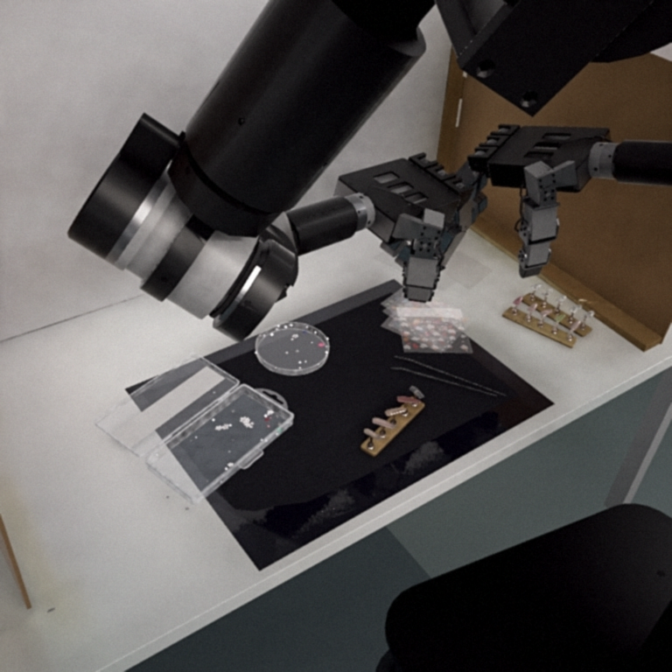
**Taking depth into account, what's the distance between the clear plastic box @ [154, 422] and the colorful sticker sheet @ [392, 301]?**
About 0.415 metres apart.

**please estimate depth for point [216, 136]**
About 0.434 metres from the camera.

**What depth would a depth sensor at the camera report for the wooden strip @ [411, 405]?**
The depth is 1.000 metres.

**How far away from the viewer does point [426, 443] sit?**
Depth: 0.958 metres.

**Where along the depth axis is the clear plastic box @ [154, 422], counting from the camera?**
Close to 0.941 metres.

**Give me the range from the camera to the colorful sticker sheet @ [392, 301].**
That's 1.175 metres.

